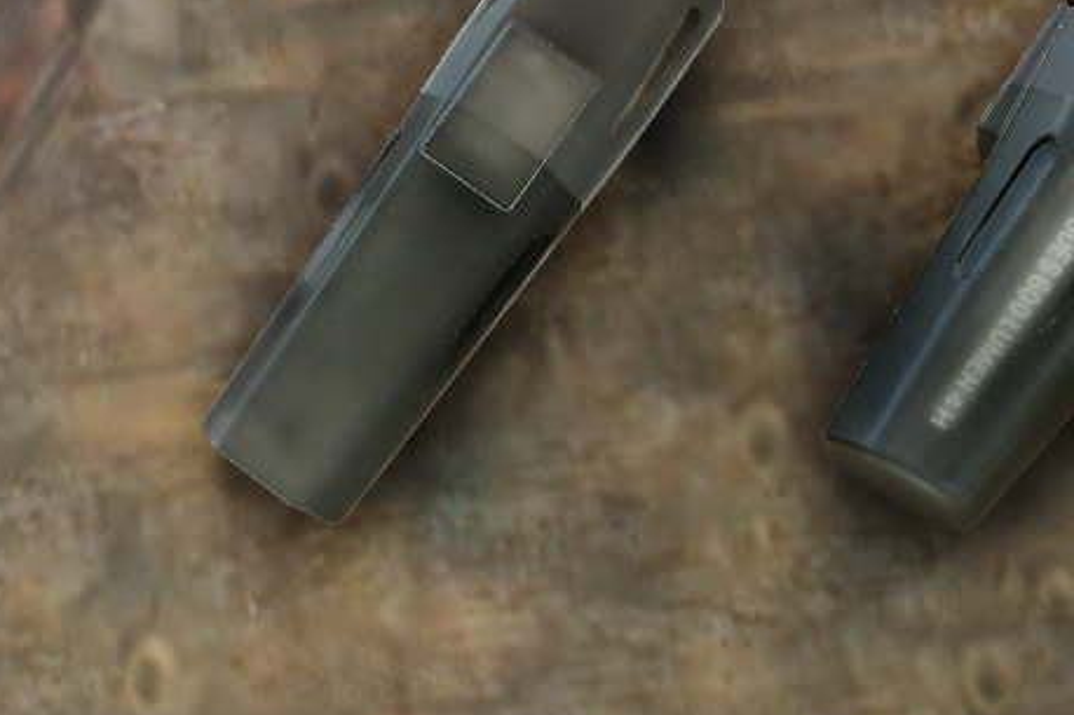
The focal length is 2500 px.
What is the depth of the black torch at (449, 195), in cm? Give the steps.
True size ≈ 3.0 cm
Opposite edges: (384, 149), (542, 262)
Apparent size = √((542 − 384)² + (262 − 149)²) = 194 px
Depth = focal length × true size / apparent size = 2500 × 3.0 / 194 = 38.7 cm
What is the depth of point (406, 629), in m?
0.38
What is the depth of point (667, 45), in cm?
37.6
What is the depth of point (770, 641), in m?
0.38
